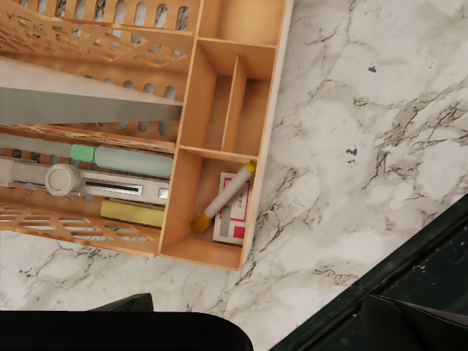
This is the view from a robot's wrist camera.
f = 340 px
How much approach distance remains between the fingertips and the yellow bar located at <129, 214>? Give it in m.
0.162m.
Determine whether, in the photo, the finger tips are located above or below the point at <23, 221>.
Below.
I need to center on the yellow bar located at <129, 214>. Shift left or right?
Left.
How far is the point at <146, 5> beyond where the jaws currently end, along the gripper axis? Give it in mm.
290mm.
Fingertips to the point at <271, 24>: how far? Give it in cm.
23.3cm.
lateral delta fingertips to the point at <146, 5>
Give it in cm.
9.9cm left.
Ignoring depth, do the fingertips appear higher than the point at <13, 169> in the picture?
No.
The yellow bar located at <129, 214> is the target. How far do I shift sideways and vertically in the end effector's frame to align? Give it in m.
0.108m left, 0.083m down.
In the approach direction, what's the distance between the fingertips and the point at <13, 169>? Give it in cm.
18.6cm.
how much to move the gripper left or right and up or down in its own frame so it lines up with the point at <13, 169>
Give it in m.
0.218m left, 0.048m down.
